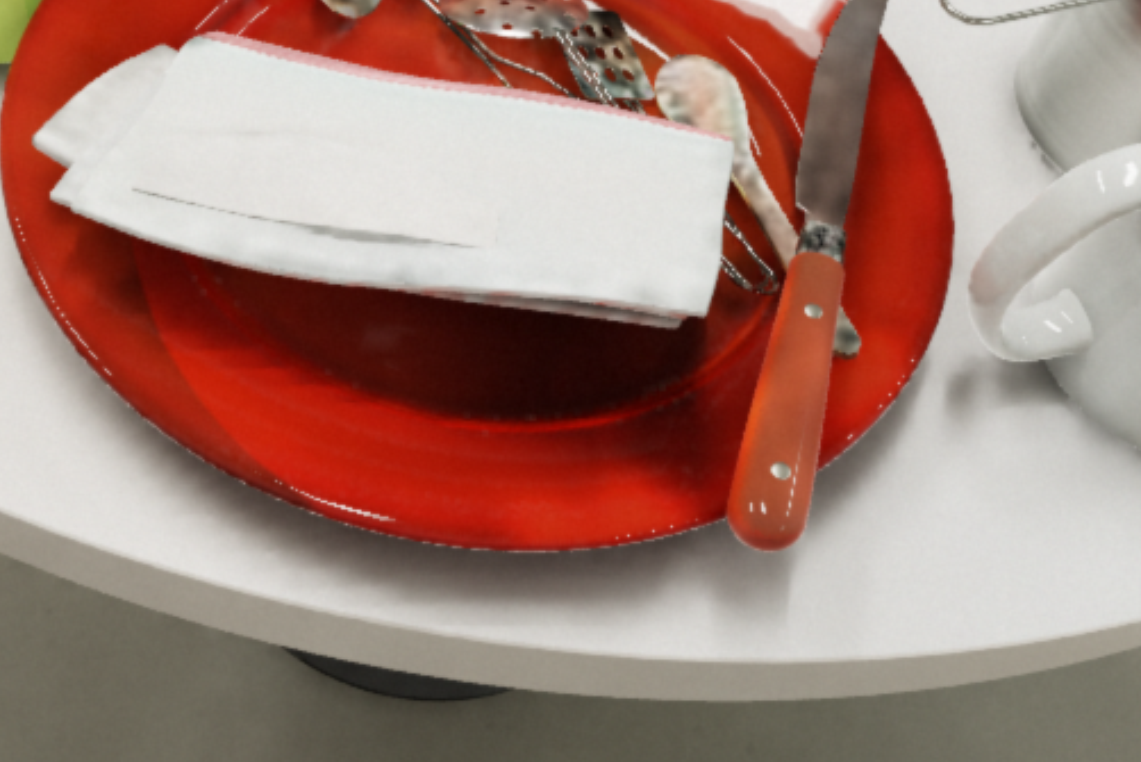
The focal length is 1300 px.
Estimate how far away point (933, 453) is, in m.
0.347
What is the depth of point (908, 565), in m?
0.329
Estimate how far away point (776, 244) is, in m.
0.355
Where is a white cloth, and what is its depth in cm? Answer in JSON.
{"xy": [226, 178], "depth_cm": 30.8}
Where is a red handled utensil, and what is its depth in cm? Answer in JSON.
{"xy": [792, 378], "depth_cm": 31.1}
